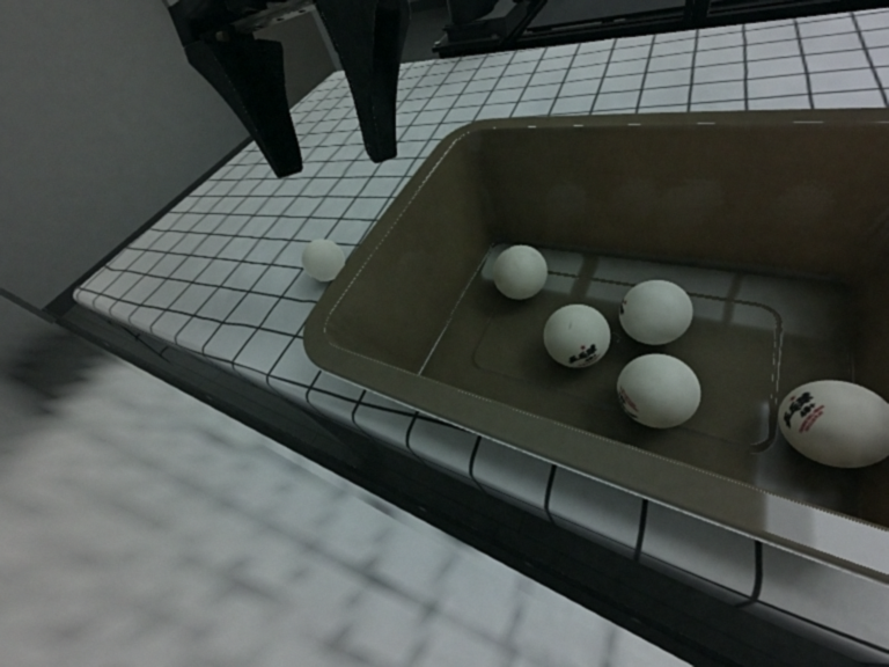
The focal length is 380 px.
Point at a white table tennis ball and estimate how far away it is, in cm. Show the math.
Location: (563, 330)
Opposite edges: (544, 335), (610, 335)
Size in the image = 610 - 544 = 66 px
Real size: about 3.8 cm
Depth = focal length * real size / size in the image = 380 * 3.8 / 66 = 21.9 cm
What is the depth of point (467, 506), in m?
0.934
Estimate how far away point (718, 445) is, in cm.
20.4
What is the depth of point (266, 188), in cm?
53.3
